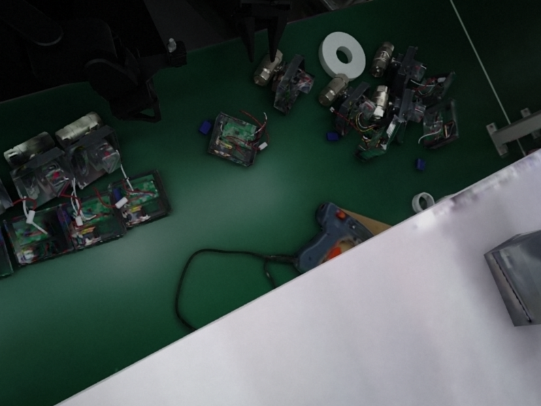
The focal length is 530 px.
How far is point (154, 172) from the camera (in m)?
0.95
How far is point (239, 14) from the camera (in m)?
1.88
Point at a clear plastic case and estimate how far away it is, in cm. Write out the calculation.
Pixel: (29, 247)
Endpoints: (11, 243), (66, 226)
Size in pixels = √((66 − 11)² + (243 − 226)²) = 58 px
Actual size ≈ 9.0 cm
Distance = focal length × actual size ÷ size in pixels = 530 × 9.0 ÷ 58 = 82.2 cm
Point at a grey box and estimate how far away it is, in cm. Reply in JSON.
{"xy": [520, 272], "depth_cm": 57.9}
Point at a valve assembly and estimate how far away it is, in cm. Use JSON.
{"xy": [404, 69], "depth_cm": 115.7}
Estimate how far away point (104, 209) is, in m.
0.92
